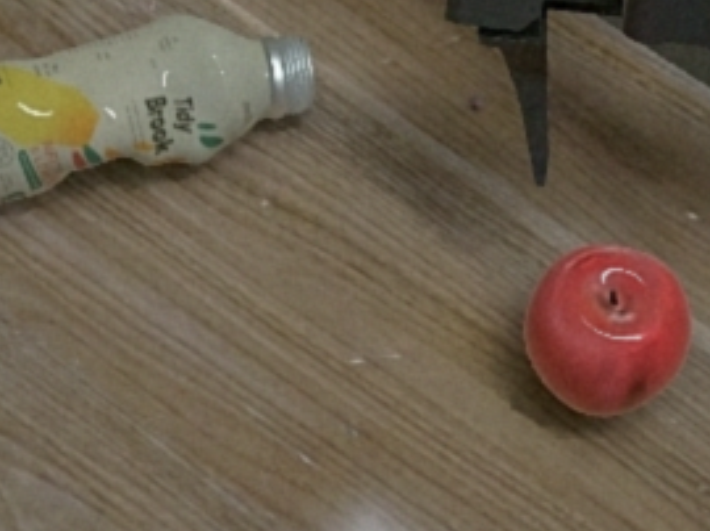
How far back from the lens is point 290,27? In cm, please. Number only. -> 97.0
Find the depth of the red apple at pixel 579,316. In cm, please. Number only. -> 82.3
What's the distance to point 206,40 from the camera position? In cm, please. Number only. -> 89.6
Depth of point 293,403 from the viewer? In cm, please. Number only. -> 88.3
